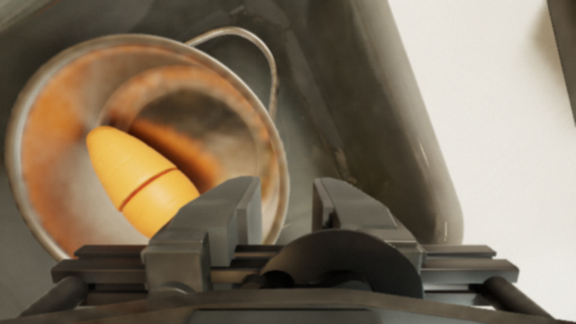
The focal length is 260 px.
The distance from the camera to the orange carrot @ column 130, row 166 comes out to thirteen centimetres.
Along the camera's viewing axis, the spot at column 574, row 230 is eleven centimetres out.
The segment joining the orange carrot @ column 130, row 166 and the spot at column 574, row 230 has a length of twenty-one centimetres.
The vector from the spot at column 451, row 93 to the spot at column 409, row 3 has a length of four centimetres.
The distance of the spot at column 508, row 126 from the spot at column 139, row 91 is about eighteen centimetres.
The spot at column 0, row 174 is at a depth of fifteen centimetres.
